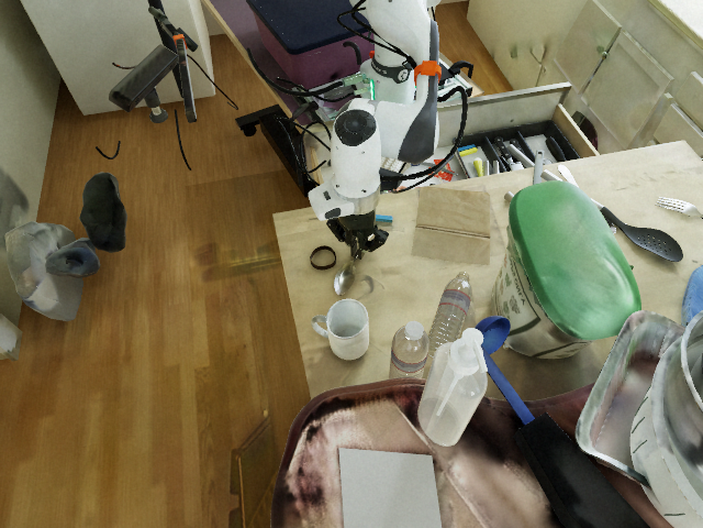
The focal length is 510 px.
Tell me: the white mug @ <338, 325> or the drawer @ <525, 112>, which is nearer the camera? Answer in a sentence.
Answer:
The nearer one is the white mug.
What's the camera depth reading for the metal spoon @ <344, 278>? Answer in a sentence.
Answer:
Its depth is about 1.08 m.
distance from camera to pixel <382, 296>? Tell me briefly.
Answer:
Maybe 1.05 m.
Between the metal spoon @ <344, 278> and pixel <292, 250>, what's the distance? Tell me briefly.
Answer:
approx 0.14 m
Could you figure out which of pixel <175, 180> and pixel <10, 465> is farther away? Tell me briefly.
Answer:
Pixel <175, 180>, I'd say.
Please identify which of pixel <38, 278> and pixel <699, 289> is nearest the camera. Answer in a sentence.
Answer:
Pixel <699, 289> is closer to the camera.
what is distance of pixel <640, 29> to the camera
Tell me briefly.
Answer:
Depth: 1.86 m.
